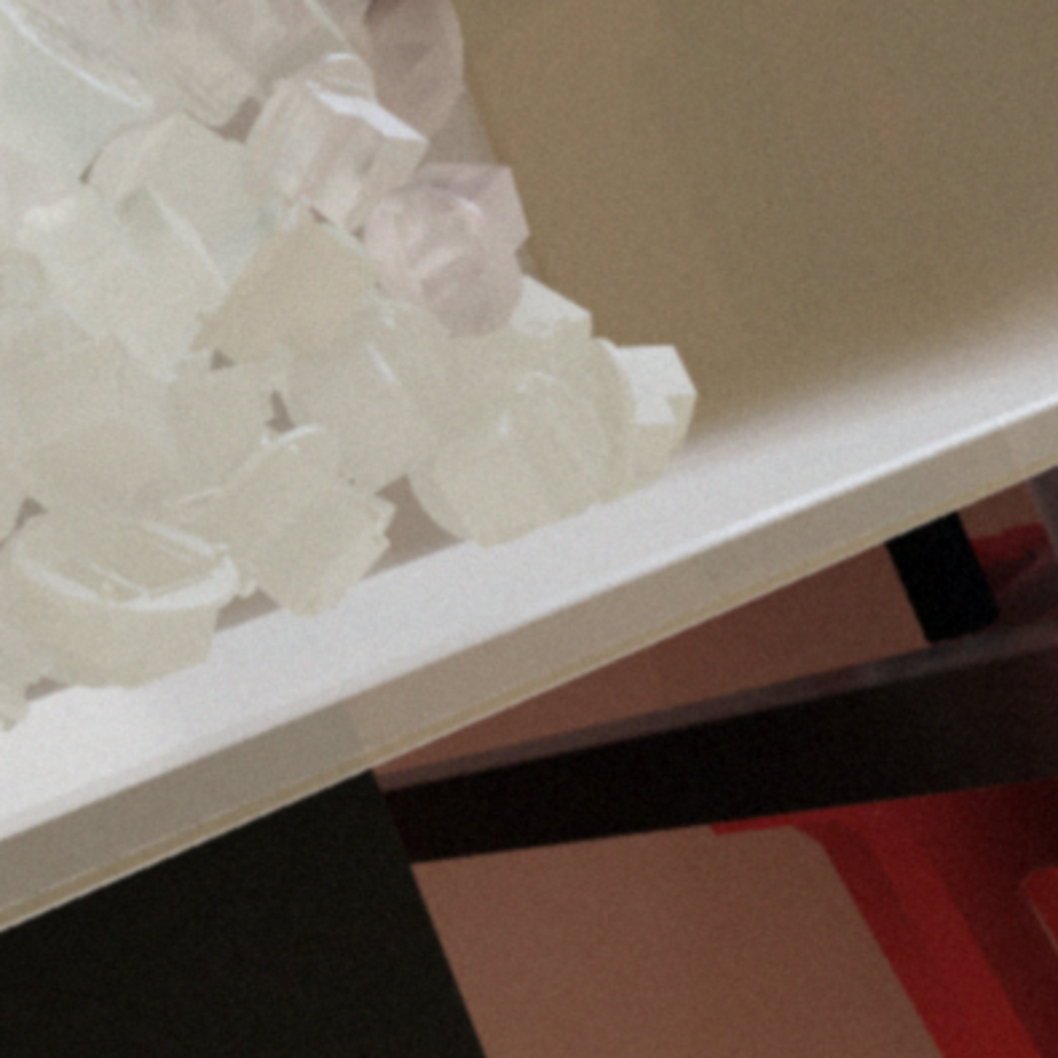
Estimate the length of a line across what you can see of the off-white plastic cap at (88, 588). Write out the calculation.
True size ≈ 2.9 cm
Endpoints: (11, 562), (213, 630)
Size in pixels = √((213 - 11)² + (630 - 562)²) = 213 px
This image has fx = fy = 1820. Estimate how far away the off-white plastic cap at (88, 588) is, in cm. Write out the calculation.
Depth = focal length · true size / size in pixels = 1820 · 2.9 / 213 = 24.8 cm
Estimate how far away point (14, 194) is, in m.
0.281
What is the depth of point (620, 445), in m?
0.311
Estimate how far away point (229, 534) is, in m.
0.262
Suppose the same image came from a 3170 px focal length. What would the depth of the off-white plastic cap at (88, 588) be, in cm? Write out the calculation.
Depth = focal length · true size / size in pixels = 3170 · 2.9 / 213 = 43.2 cm
